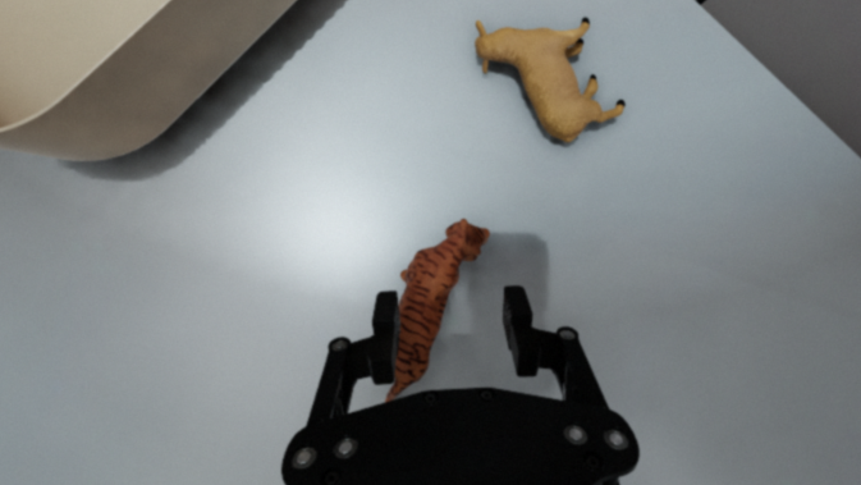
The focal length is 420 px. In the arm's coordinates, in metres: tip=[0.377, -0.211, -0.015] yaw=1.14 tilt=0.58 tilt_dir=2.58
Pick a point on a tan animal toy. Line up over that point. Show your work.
Tan animal toy: pixel (546, 97)
Spot straight below the gripper: (442, 301)
Gap right in the image ≈ 0.067 m
Gap up in the image ≈ 0.111 m
Image right, in the arm's axes = (cos(yaw), sin(yaw)) = (cos(1.14), sin(1.14)) = (0.418, 0.909)
Image up, in the arm's axes = (-sin(yaw), cos(yaw)) = (-0.909, 0.418)
Move = gap right × image right + gap up × image up = 0.067 × (0.418, 0.909) + 0.111 × (-0.909, 0.418) = (-0.073, 0.107) m
New position = tip + move = (0.377, -0.211) + (-0.073, 0.107) = (0.304, -0.104) m
Distance to move = √((-0.073)² + 0.107²) = 0.130 m
Lined up before the move (within 0.02 m)? 0.130 ≥ 0.02, so no
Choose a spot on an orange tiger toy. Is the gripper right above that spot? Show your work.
Orange tiger toy: pixel (413, 356)
Spot straight below the gripper: (442, 301)
Gap right in the image ≈ -0.015 m
Gap up in the image ≈ -0.025 m
Image right, in the arm's axes = (cos(yaw), sin(yaw)) = (cos(1.14), sin(1.14)) = (0.418, 0.909)
Image up, in the arm's axes = (-sin(yaw), cos(yaw)) = (-0.909, 0.418)
Move = gap right × image right + gap up × image up = -0.015 × (0.418, 0.909) + (-0.025) × (-0.909, 0.418) = (0.016, -0.024) m
New position = tip + move = (0.377, -0.211) + (0.016, -0.024) = (0.393, -0.235) m
Distance to move = √(0.016² + (-0.024)²) = 0.029 m
Lined up (within 0.02 m)? 0.029 ≥ 0.02, so no
